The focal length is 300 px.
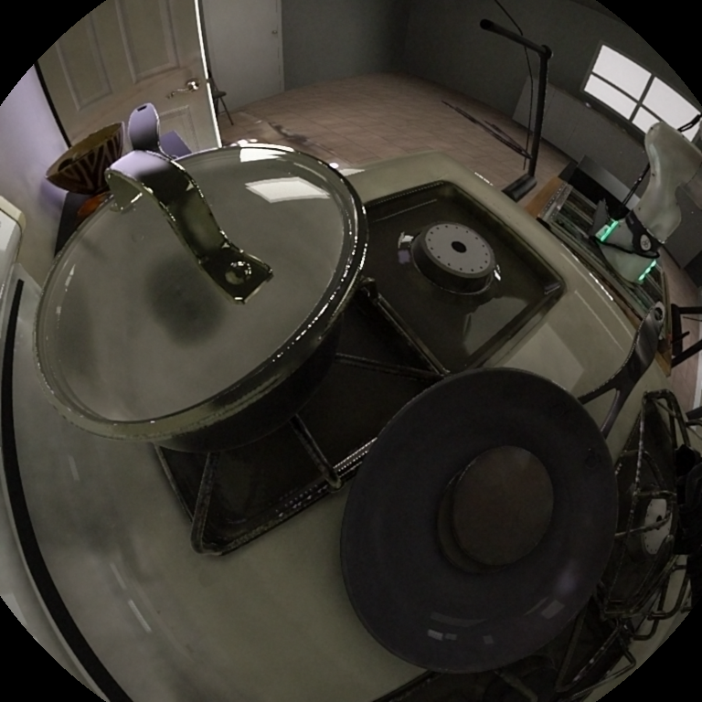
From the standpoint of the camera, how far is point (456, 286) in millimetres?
274

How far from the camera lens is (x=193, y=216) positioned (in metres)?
0.075

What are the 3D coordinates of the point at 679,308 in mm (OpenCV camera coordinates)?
(1106, -143, 536)

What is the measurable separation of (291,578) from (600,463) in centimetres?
24.0

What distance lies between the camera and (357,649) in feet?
0.424

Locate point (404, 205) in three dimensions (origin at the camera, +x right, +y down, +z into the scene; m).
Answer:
(0.067, -0.184, 0.337)

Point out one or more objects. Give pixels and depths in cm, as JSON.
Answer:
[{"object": "saucepan lid", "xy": [223, 317], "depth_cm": 8.3}, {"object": "grate", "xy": [668, 393], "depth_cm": 15.4}, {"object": "frying pan", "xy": [430, 430], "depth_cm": 19.3}, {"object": "striped bowl", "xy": [84, 159], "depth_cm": 44.6}]

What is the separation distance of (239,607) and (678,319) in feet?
4.058

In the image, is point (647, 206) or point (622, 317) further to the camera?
point (647, 206)

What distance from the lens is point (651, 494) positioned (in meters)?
0.126

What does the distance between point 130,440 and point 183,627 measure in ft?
0.623

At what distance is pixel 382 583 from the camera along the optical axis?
14.5cm

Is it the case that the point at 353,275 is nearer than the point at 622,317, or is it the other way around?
the point at 353,275

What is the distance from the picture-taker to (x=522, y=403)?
0.194m

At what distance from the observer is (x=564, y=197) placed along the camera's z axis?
654mm

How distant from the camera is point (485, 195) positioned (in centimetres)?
33.3

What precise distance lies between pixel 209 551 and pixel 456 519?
0.160m

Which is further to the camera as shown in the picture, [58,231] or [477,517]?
[58,231]
